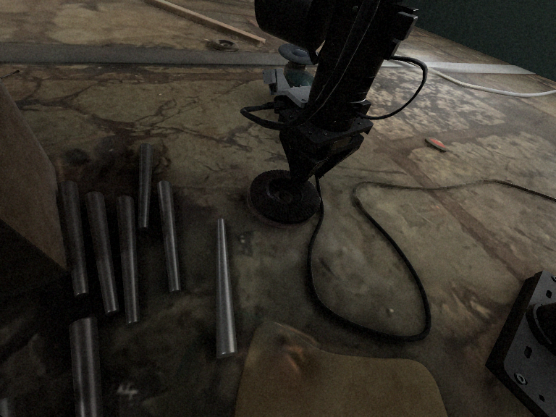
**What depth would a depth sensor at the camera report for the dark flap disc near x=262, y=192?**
0.313 m.

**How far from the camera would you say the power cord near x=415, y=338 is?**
0.239 m.

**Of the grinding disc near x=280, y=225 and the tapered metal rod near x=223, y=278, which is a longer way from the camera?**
The grinding disc.

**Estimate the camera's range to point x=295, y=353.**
0.213 m.

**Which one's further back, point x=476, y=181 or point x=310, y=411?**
Point x=476, y=181.

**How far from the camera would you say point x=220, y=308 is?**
0.215 m.

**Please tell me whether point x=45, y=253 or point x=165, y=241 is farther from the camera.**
Point x=165, y=241.

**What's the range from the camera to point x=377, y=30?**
0.169 m.

